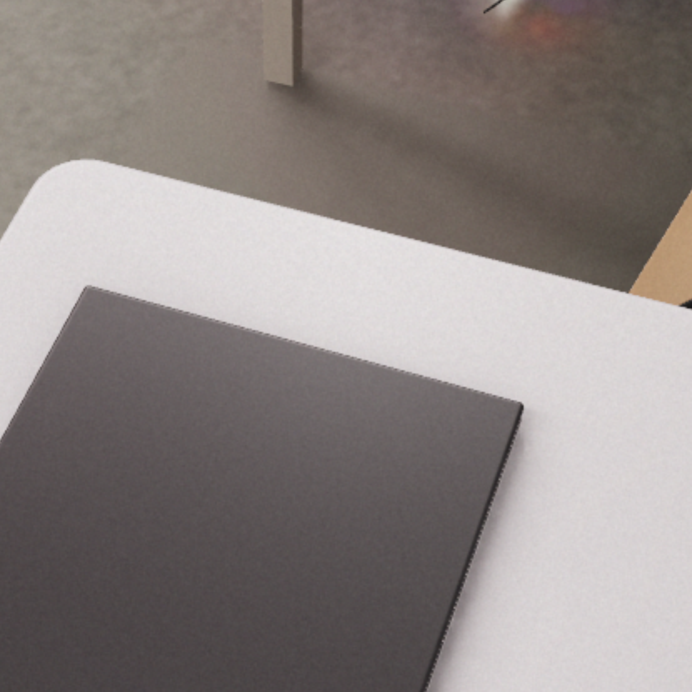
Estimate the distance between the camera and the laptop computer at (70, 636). 27.4 inches
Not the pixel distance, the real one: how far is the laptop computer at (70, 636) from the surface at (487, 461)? 8.3 inches
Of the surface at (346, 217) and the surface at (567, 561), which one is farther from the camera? the surface at (346, 217)
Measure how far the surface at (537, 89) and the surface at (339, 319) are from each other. 53.6 inches
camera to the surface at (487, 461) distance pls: 29.9 inches
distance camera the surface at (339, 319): 32.9 inches
